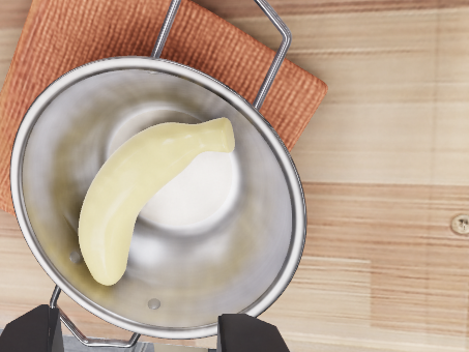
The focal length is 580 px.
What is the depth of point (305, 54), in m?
0.19
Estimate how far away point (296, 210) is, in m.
0.17
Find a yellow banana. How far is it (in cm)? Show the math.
Position in the image: (136, 164)
Endpoints: (82, 254), (197, 124)
Size in pixels = sqrt((197 - 82)^2 + (254 - 124)^2) = 174 px
Real size ≈ 6.1 cm
Depth = focal length * real size / size in pixels = 580 * 6.1 / 174 = 20.3 cm
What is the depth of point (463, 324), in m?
0.21
